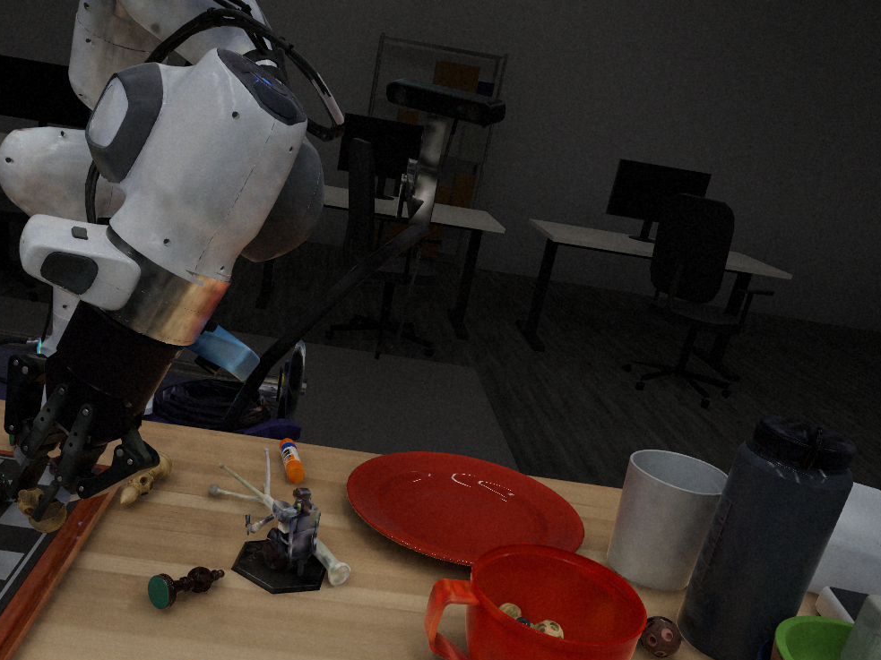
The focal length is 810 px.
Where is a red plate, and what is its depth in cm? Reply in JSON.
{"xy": [453, 514], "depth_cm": 89.3}
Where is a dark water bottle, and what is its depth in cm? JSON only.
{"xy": [768, 545], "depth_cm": 66.8}
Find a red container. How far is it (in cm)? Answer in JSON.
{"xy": [603, 644], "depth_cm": 57.9}
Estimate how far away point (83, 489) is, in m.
0.58
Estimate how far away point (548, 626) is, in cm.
65.6
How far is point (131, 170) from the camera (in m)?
0.53
